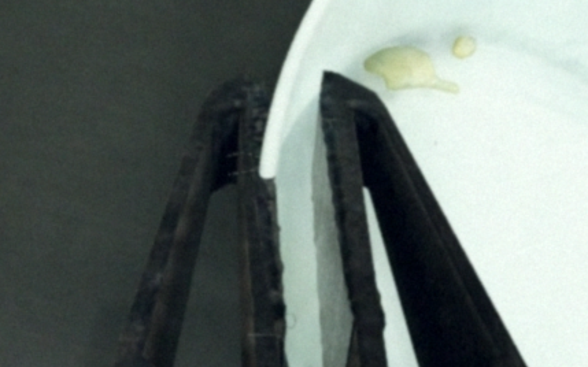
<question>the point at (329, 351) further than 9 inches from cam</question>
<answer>No</answer>
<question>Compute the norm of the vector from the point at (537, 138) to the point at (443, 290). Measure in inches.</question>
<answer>3.3 inches</answer>
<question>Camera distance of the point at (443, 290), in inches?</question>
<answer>3.7 inches</answer>
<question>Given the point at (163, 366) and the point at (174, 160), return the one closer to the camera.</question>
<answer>The point at (163, 366)</answer>
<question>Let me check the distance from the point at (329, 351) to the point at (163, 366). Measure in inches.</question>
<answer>0.7 inches</answer>
